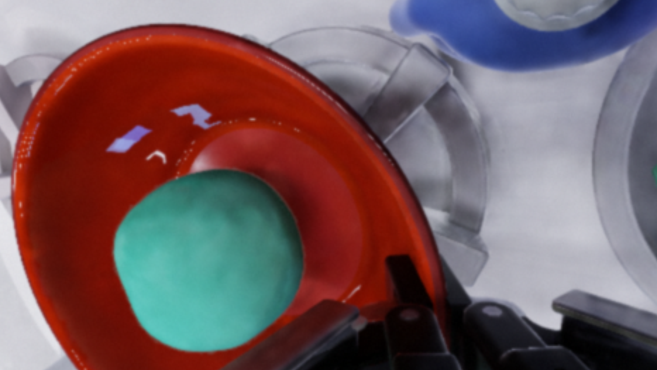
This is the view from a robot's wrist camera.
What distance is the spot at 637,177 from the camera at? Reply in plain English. 0.220 m or so.
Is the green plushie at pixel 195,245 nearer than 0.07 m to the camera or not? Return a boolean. false
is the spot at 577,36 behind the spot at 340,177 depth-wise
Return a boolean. false
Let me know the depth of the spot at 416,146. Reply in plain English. Somewhere near 0.219 m.
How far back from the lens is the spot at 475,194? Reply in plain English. The camera is 0.211 m from the spot at 475,194.
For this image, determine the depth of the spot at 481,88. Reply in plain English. 0.210 m or so.
